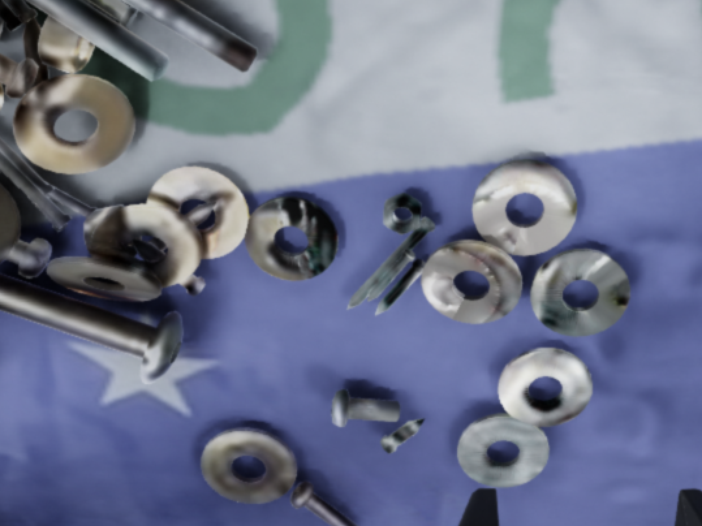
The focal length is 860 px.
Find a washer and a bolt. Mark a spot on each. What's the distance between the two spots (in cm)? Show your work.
Washer: at (491, 205), depth: about 13.6 cm
Bolt: at (119, 333), depth: about 13.9 cm
Gap across the image: about 6.3 cm
Depth gap = 13.9 - 13.6 = 0.3 cm
Total distance = sqrt(gap across the image^2 + depth gap^2) = sqrt(6.3^2 + 0.3^2) = 6.3 cm
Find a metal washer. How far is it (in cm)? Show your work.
Location: (508, 380)
Opposite edges: (499, 387), (592, 387)
Apparent span = 592 - 499 = 93 px
Actual span: about 1.6 cm
Distance = focal length * actual span / apparent span = 860 * 1.6 / 93 = 14.8 cm
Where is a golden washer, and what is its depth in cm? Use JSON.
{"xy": [35, 107], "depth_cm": 12.1}
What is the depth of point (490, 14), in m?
0.125
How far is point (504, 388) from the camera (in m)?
0.151
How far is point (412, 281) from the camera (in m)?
0.142
